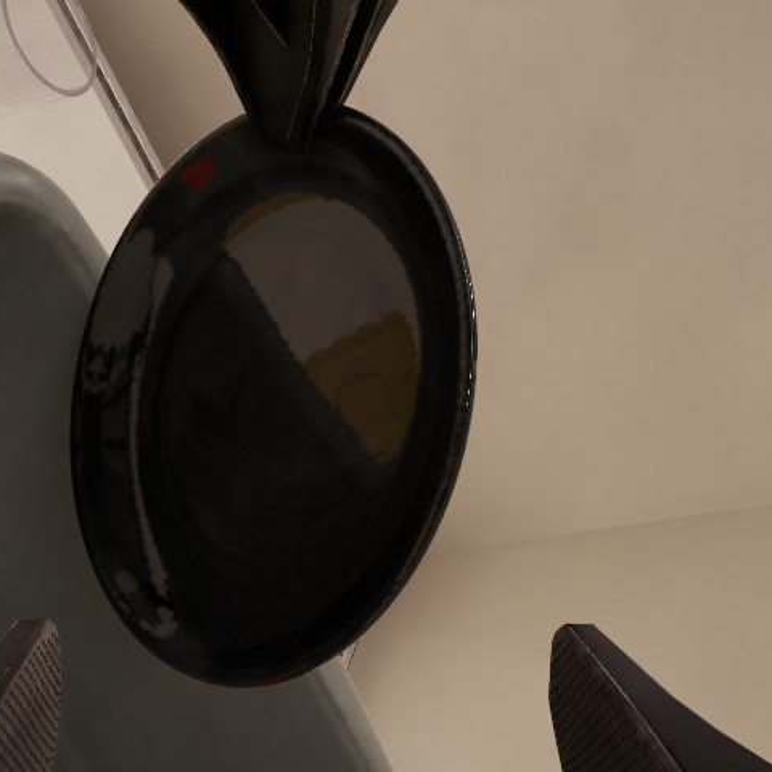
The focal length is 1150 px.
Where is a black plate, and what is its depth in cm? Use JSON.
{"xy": [343, 422], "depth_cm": 29.0}
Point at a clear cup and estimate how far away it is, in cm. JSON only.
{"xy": [50, 45], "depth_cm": 57.3}
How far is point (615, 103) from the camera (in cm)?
66.2
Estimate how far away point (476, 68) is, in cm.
67.7
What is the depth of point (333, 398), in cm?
29.4
